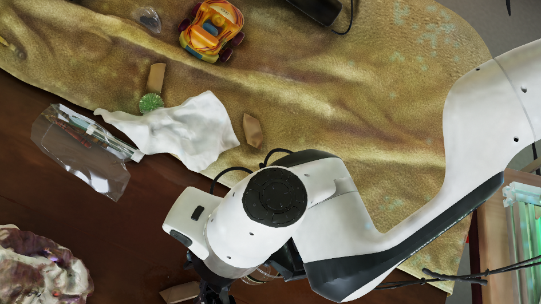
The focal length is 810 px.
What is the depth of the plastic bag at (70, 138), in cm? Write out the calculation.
Physical span ≈ 15.9 cm
Opposite edges: (38, 116), (129, 179)
Span in the image = √((129 - 38)² + (179 - 116)²) = 111 px
Distance = focal length × physical span / span in the image = 810 × 15.9 / 111 = 116.0 cm
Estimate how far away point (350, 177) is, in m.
0.989
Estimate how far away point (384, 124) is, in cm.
147.1
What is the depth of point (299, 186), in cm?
88.1
